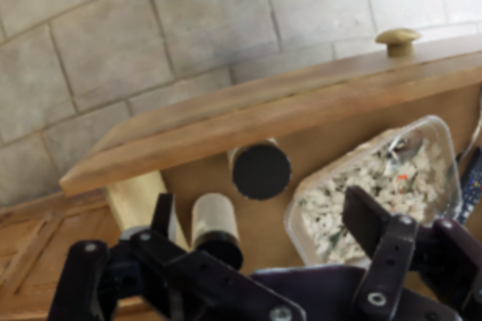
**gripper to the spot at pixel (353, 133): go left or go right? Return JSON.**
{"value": "right"}

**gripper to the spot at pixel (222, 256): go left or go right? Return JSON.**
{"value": "left"}

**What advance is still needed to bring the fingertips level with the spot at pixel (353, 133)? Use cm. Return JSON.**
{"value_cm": 15.5}

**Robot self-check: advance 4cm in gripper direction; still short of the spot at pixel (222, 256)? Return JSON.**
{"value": true}

